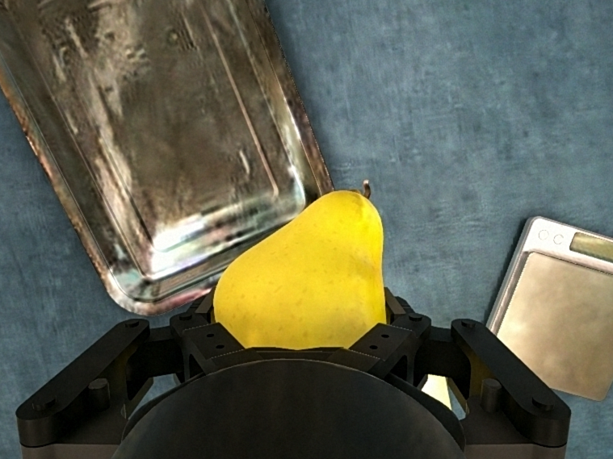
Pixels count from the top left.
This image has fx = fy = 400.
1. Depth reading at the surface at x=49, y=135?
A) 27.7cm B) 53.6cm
A
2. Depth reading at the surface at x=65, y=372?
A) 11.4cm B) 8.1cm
A
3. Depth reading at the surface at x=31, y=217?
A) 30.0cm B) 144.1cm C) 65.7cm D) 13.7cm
A
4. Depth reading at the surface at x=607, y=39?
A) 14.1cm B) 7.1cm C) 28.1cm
C
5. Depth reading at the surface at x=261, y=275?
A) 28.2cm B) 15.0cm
B
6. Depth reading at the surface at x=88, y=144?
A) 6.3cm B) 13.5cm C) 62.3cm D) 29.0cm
D
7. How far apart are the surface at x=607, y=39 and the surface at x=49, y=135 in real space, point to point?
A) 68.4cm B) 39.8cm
B
